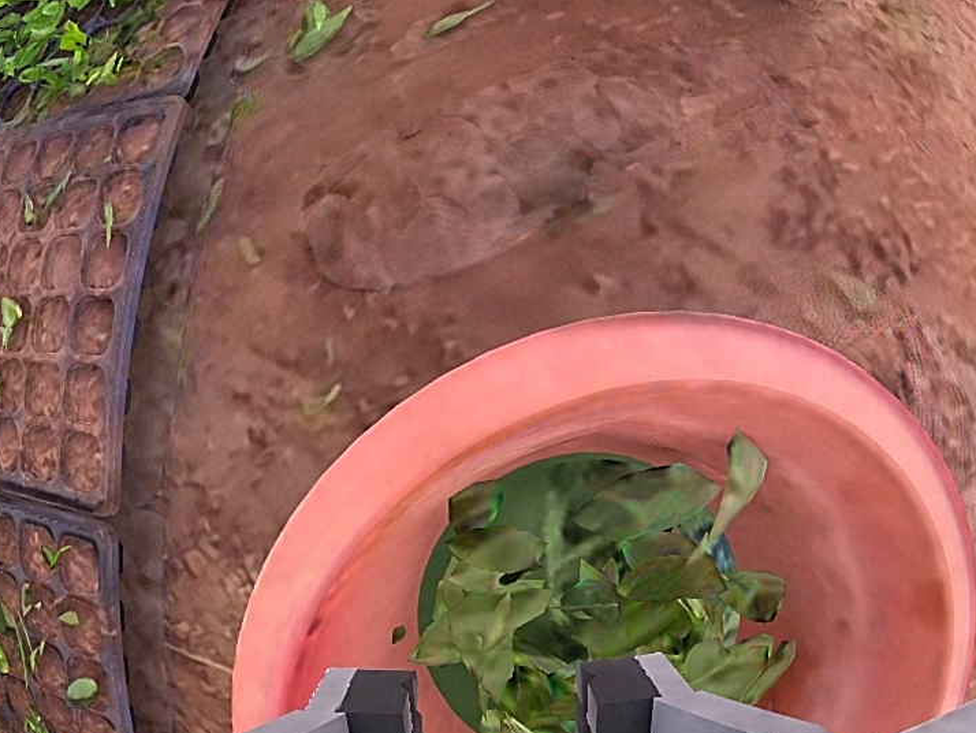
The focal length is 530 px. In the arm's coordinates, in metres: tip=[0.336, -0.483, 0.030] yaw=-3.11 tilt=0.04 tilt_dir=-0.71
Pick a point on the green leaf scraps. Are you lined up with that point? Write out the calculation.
Green leaf scraps: at (500, 536)
Going straight down, the gripper lands at: (496, 563)
Offset right in the picture ≈ 0.002 m
Offset up in the picture ≈ 0.009 m
Picture right, in the arm's axes = (cos(yaw), sin(yaw)) = (cos(-3.11), sin(-3.11)) = (-1.000, -0.032)
Picture up, in the arm's axes = (-sin(yaw), cos(yaw)) = (0.032, -1.000)
Move = offset right * picture right + offset up * picture up = 0.002 * (-1.000, -0.032) + 0.009 * (0.032, -1.000) = (-0.002, -0.009) m
Target = tip + move = (0.336, -0.483) + (-0.002, -0.009) = (0.334, -0.492) m
Length of the move = sqrt((-0.002)^2 + (-0.009)^2) = 0.009 m
Lined up (within 0.02 m)? 0.009 < 0.02, so yes
